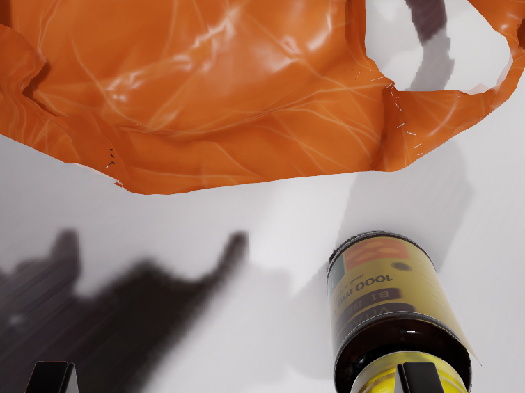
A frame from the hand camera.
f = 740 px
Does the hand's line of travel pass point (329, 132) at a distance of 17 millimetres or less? no
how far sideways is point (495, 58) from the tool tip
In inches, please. 4.1 inches to the right
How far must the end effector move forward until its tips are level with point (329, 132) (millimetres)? 147 millimetres
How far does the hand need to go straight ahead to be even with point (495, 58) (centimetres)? 18.0 centimetres
